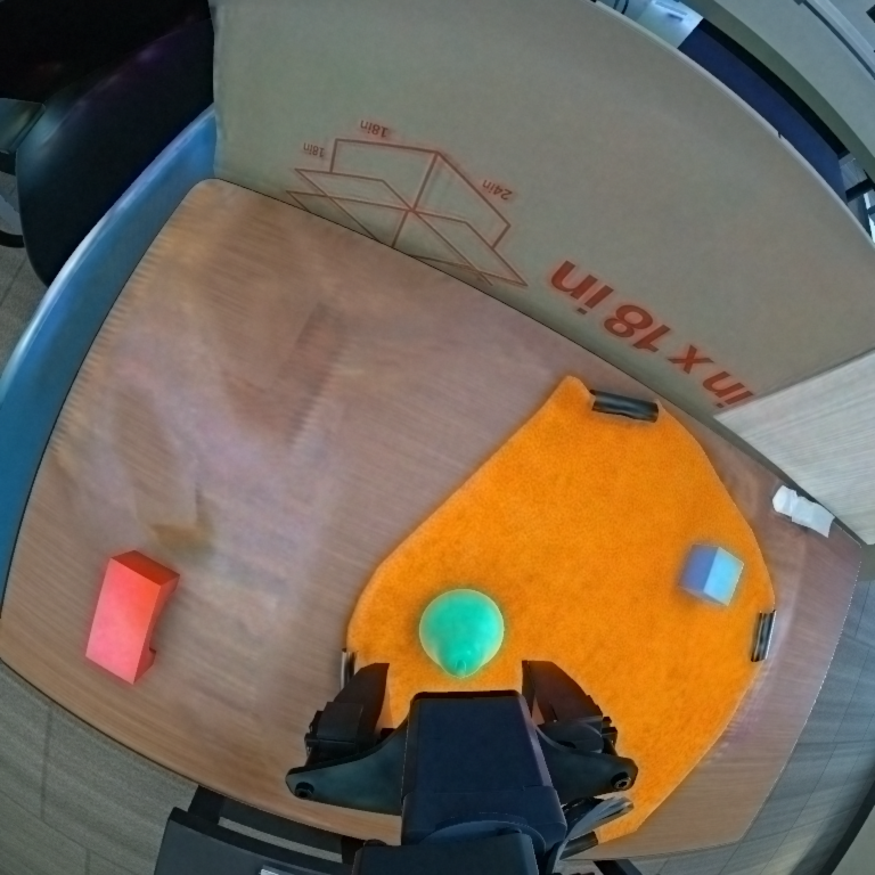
### move needed by the fingertips to reach the blue cube block at (711, 565), gripper frame
Tell me briefly.
It needs 16.0 cm right, 1.7 cm up and 7.2 cm forward.

### What's the forward offset of the green pear at (459, 627) from the fingertips along the tool axis? Tell me briefly.
Something like 2.4 cm.

### How far should the end effector advance along its axis to be level with the red arch block at (131, 590)? Tell me briefly.
About 0.7 cm.

